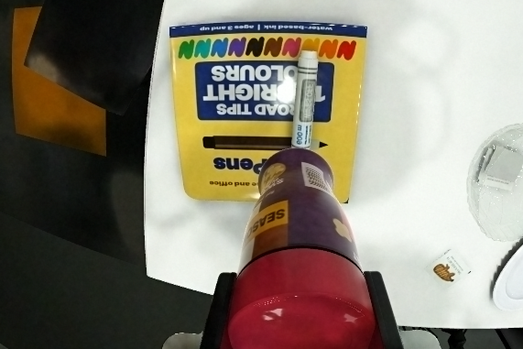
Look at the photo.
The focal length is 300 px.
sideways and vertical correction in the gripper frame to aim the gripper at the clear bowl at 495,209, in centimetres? right 22.4 and down 7.0
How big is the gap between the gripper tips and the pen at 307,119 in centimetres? 15.0
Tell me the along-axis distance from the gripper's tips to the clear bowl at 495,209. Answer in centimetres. 16.1
